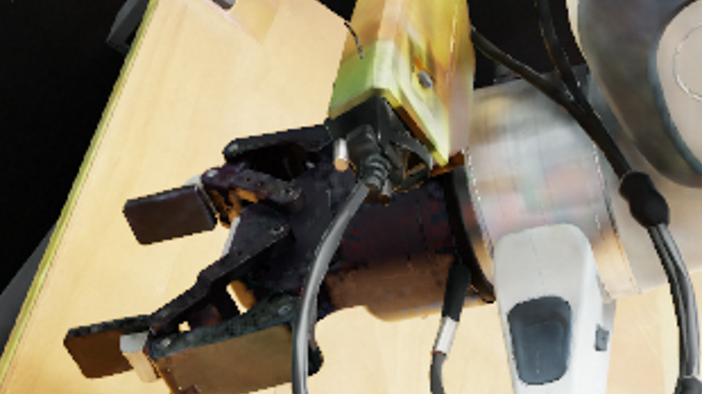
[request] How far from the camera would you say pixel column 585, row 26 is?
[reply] Pixel column 585, row 26 sits 491 millimetres from the camera.
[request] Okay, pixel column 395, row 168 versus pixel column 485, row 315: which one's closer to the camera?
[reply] Between pixel column 395, row 168 and pixel column 485, row 315, the one that comes first in depth is pixel column 395, row 168.
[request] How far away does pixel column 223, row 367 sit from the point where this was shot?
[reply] In camera coordinates, pixel column 223, row 367 has a depth of 565 millimetres.
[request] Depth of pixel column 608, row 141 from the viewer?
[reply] The estimated depth of pixel column 608, row 141 from the camera is 532 millimetres.
